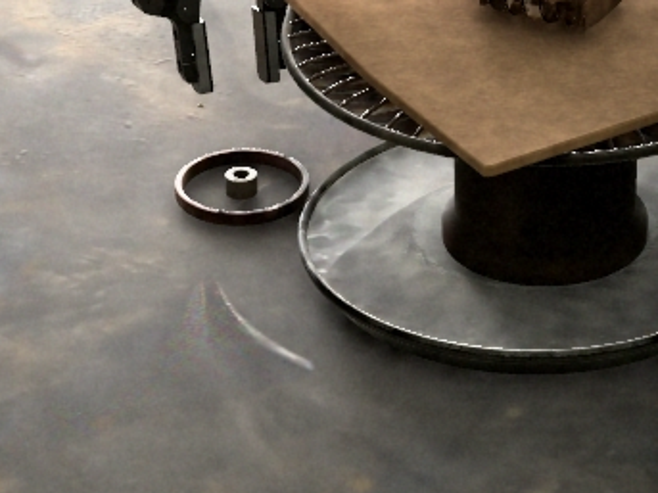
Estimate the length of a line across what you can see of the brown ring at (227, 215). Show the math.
Actual span ≈ 6.9 cm
Edge pixels: (174, 187), (308, 187)
Apparent span = 308 − 174 = 134 px
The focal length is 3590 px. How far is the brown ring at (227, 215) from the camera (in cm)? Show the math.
Depth = focal length × actual span / apparent span = 3590 × 6.9 / 134 = 184.9 cm
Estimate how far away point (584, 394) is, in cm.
167.9
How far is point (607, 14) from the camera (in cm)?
168.2
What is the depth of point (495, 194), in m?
1.711
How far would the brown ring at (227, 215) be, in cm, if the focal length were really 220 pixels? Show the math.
Depth = focal length × actual span / apparent span = 220 × 6.9 / 134 = 11.3 cm
